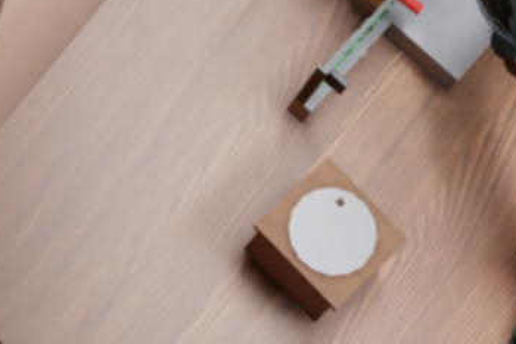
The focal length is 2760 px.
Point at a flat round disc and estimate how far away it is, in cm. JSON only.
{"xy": [333, 250], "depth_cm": 368.0}
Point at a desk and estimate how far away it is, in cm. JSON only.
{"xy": [338, 288], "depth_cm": 366.9}
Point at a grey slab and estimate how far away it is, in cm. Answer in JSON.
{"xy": [428, 37], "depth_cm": 388.6}
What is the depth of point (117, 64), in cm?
381.0
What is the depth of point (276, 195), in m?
3.811
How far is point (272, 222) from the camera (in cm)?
367.3
